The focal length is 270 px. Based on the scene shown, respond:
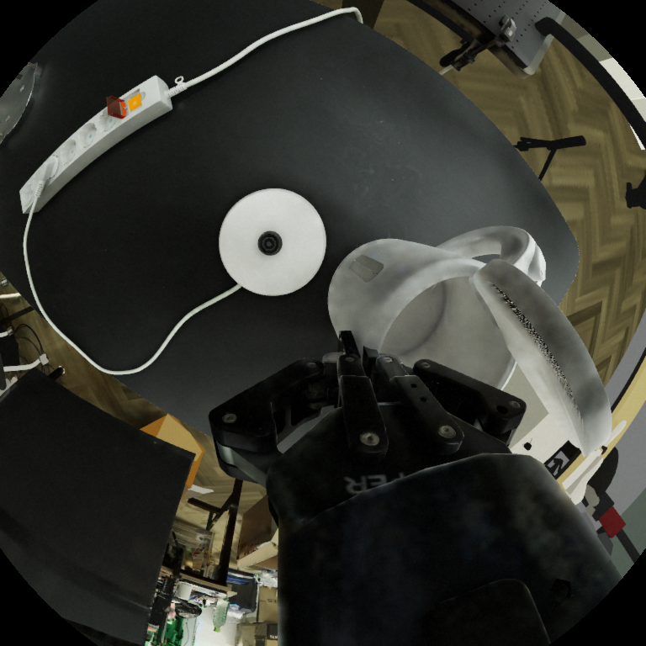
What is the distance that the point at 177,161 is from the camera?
275mm

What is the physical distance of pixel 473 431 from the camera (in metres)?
0.081

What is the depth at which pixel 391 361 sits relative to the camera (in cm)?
12.7

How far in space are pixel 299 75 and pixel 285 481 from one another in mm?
403

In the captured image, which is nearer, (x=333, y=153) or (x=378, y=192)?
(x=333, y=153)

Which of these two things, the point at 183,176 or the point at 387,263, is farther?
the point at 183,176

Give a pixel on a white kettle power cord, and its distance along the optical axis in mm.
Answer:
(166, 341), 356 mm

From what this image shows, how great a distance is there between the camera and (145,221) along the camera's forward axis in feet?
0.980

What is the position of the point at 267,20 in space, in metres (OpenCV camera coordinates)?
(-0.077, -0.422, 0.201)

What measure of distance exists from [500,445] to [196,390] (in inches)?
16.69

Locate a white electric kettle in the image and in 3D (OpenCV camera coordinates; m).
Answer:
(479, 339), at (0.138, 0.014, 0.211)

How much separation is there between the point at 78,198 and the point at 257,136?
304mm

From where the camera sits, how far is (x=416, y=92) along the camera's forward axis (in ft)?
0.842

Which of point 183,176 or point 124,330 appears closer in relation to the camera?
point 183,176

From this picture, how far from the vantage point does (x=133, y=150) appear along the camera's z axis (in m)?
0.258

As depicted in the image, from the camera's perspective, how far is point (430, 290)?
0.277 m

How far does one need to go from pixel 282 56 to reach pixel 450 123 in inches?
9.62

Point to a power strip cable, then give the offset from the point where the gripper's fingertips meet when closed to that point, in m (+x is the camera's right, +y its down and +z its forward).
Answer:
[217, 69], offset (-0.152, -0.336, 0.044)

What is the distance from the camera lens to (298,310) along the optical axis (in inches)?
14.13

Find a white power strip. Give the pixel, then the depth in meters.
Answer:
(78,145), 0.209 meters

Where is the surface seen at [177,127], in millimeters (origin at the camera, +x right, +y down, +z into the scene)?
(-192, -258, 256)
